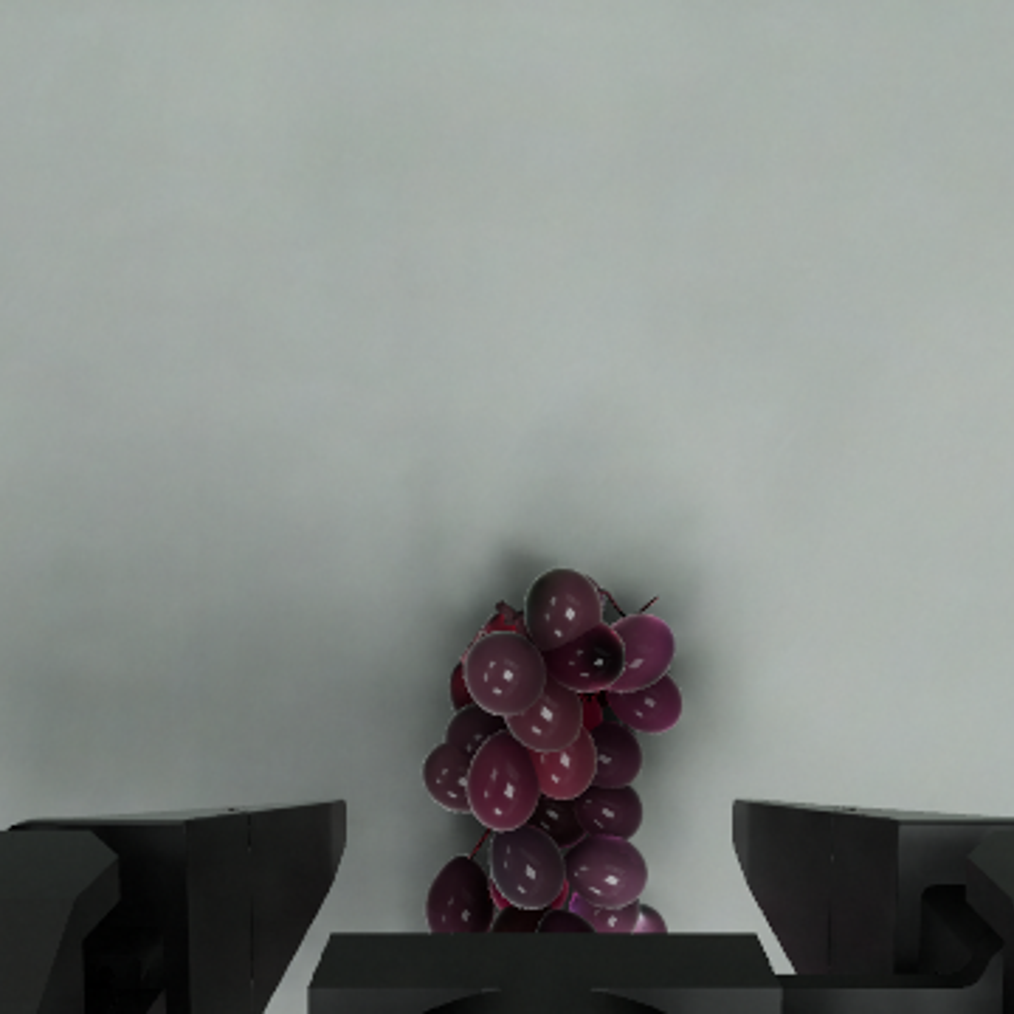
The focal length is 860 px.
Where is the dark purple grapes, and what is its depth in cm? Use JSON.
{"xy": [514, 680], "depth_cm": 18.4}
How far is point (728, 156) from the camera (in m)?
0.212
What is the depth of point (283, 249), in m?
0.203
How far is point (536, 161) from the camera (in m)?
0.206
